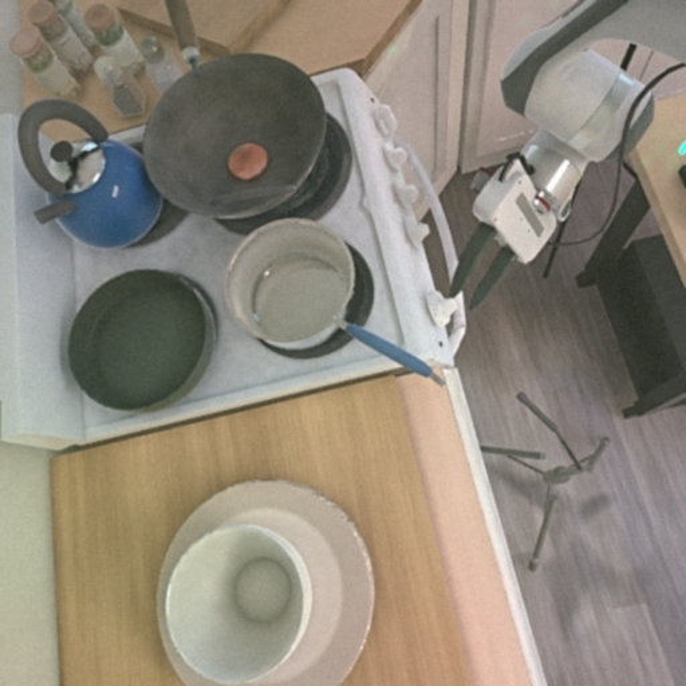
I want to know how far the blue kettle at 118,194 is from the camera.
78.7 centimetres.

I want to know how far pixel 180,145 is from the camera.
86.5 centimetres.

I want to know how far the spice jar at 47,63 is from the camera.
90.7 centimetres.

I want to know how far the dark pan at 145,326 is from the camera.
81.5 centimetres.

